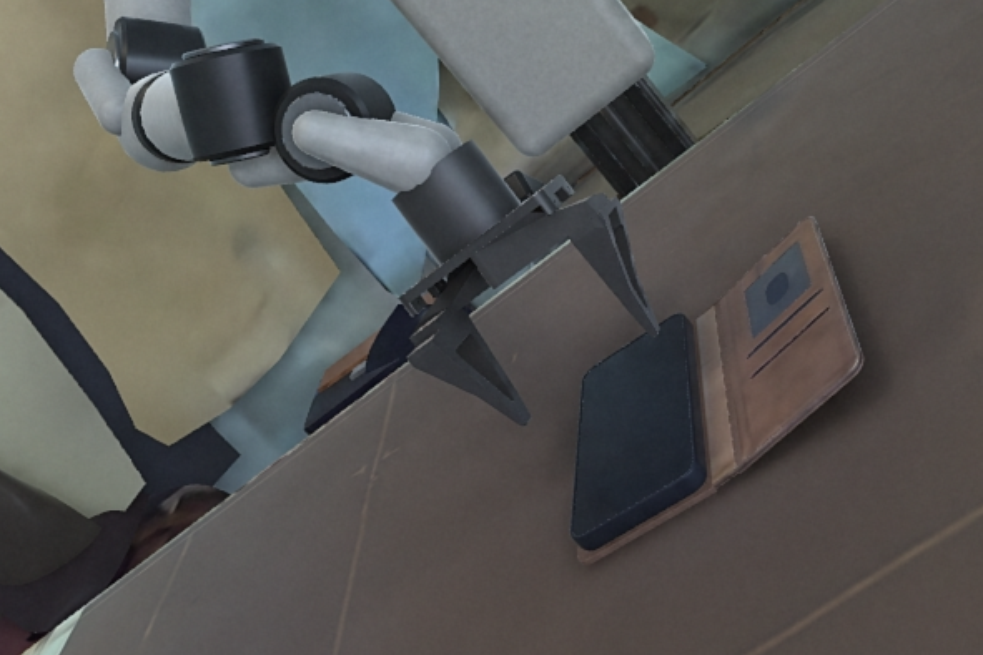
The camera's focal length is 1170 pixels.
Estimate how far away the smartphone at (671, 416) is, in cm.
62.2
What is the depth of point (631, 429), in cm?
63.6
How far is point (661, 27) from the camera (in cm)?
182.6
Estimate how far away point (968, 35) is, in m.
0.773
